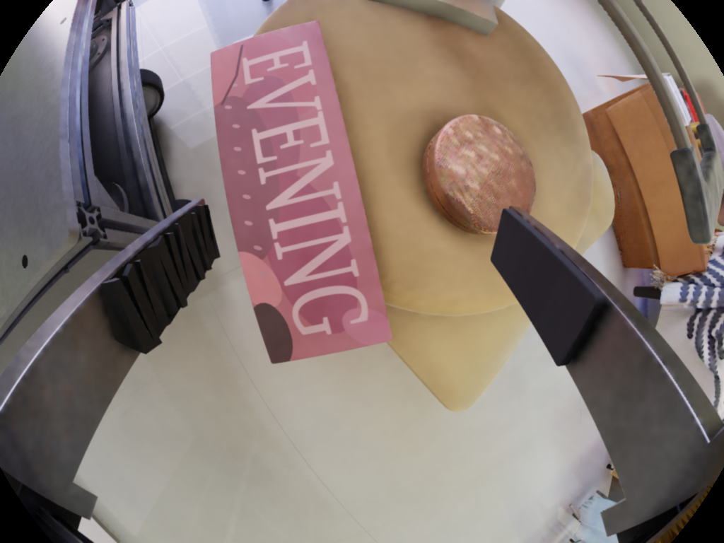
### Which is further into the scene, the spot at 443,2 or the spot at 621,100?
I'd go with the spot at 621,100.

### What's farther from the viewpoint: the round compact at 486,164 or the spot at 411,438?
My answer is the spot at 411,438.

### Camera-wise, the spot at 171,314 or the pink lettered palette at 264,102, which is closer?
Closer: the spot at 171,314

### What's the camera's distance to the spot at 419,23?
Looks like 0.154 meters.

### What is the depth value of the spot at 640,211?
It's about 0.556 meters away.

### Can you tell how far the spot at 485,169 is from the camera?
0.139 meters from the camera.

